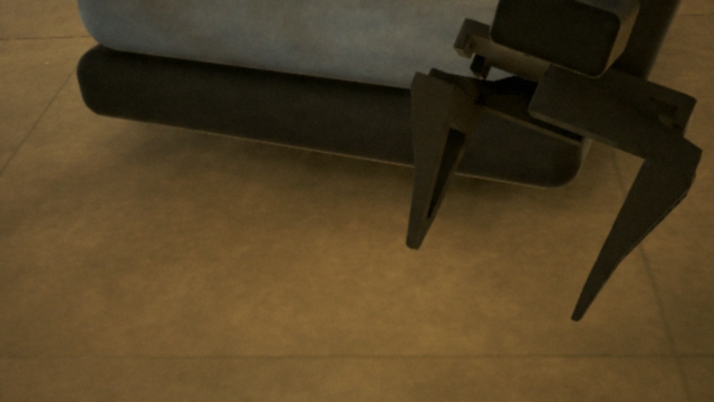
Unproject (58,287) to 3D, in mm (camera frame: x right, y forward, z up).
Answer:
(-243, 755, -70)

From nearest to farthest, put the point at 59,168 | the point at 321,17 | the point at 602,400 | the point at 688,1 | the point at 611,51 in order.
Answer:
1. the point at 611,51
2. the point at 602,400
3. the point at 321,17
4. the point at 59,168
5. the point at 688,1

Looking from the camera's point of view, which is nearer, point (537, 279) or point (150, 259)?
point (537, 279)

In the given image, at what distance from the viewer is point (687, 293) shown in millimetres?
697

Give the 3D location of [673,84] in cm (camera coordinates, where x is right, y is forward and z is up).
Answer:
(33.4, 97.7, 12.3)

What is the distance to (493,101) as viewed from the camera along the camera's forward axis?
43.5 cm

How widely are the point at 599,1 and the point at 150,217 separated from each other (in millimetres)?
590

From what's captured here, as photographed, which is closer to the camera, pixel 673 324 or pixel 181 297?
pixel 673 324

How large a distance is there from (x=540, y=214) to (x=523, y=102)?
1.237ft

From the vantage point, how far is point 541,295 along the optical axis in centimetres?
70.6

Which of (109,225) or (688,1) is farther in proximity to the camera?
(688,1)

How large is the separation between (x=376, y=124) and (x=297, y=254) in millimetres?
126

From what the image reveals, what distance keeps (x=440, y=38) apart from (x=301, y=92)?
14.1 cm

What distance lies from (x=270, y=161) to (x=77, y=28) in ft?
1.525

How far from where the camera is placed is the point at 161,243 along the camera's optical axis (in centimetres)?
79.6

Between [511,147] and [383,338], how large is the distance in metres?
0.184

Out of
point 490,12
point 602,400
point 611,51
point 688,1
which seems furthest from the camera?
point 688,1

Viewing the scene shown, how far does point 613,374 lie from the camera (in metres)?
0.632

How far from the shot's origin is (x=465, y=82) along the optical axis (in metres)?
0.413

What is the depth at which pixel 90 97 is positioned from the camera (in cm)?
88.9

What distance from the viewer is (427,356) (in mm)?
659

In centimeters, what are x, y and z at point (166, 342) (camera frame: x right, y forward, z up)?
(-14.2, 69.0, -10.5)

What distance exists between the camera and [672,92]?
1.207 ft
